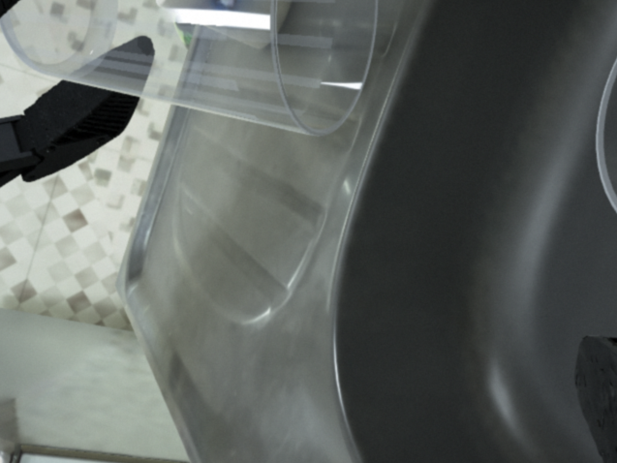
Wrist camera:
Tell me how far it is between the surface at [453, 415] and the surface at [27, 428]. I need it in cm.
83.6 cm
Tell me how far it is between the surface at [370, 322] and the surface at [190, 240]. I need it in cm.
27.6 cm
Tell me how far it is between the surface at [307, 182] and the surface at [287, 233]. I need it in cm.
3.4 cm
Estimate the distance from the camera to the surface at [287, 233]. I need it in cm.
46.1 cm
